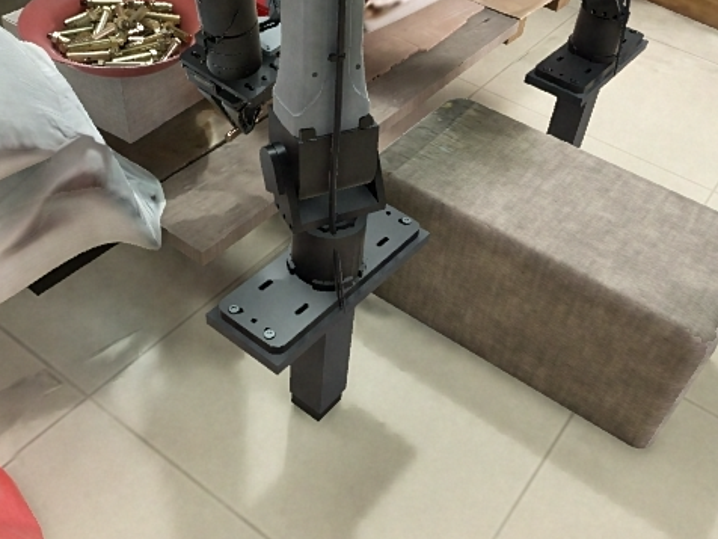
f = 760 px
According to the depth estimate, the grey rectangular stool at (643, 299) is 0.70 m from the camera.
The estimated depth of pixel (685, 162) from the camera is 1.18 m.
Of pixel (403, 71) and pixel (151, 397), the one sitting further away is pixel (403, 71).
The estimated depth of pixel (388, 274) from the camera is 0.68 m.
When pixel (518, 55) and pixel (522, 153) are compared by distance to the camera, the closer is pixel (522, 153).
